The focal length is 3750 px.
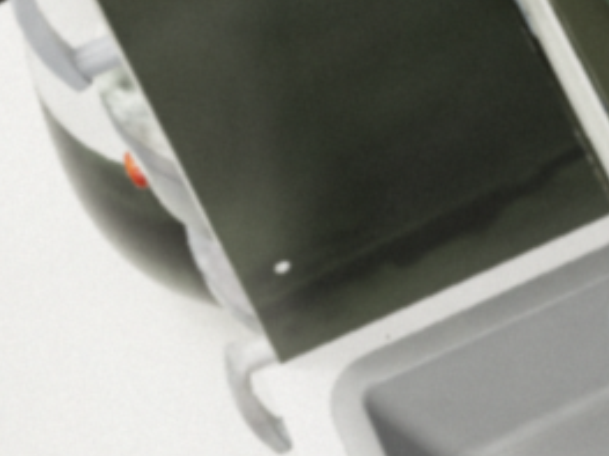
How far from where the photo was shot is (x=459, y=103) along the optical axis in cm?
159.0

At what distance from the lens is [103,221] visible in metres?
2.227

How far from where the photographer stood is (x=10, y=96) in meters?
2.450

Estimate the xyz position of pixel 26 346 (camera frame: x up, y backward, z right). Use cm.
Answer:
(-7.4, -235.5, -17.4)

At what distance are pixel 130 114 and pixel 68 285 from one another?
628 mm

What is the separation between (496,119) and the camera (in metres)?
1.610

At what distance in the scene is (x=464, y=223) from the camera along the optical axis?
1.668 meters

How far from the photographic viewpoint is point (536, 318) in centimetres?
169.2

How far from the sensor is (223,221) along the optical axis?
159.7 cm

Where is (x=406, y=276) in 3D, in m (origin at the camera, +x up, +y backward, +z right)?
(-0.022, -1.687, 0.046)

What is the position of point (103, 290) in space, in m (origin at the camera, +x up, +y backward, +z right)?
(-0.039, -2.362, -0.127)

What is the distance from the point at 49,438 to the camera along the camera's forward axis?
2319 millimetres

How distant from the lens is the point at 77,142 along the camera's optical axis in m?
2.156
